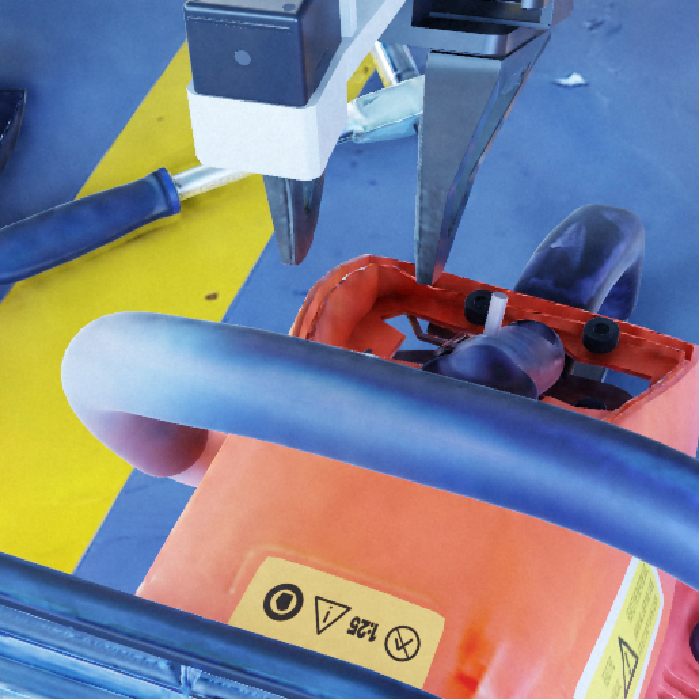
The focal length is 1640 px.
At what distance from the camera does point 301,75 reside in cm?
38.3

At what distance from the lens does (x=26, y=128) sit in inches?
33.29

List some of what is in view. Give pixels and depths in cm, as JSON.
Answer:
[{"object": "ratchet", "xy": [97, 228], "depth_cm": 76.4}]

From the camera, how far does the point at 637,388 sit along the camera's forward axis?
71.5 cm

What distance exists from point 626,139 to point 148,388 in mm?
510

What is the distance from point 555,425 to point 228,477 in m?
0.11

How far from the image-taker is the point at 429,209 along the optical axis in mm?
481

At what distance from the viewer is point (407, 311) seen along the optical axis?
0.55 m

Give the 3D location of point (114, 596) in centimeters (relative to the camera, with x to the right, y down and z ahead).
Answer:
(-3.9, 4.1, 26.9)

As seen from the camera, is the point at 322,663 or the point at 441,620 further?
the point at 441,620

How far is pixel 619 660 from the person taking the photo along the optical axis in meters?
0.41

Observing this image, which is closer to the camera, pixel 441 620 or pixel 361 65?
pixel 441 620

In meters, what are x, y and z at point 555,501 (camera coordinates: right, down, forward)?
(0.041, 0.030, 0.327)

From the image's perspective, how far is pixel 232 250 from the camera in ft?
2.56

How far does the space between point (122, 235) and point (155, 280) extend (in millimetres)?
28

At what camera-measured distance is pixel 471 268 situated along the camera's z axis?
0.77 metres

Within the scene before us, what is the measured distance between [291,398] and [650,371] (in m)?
0.22
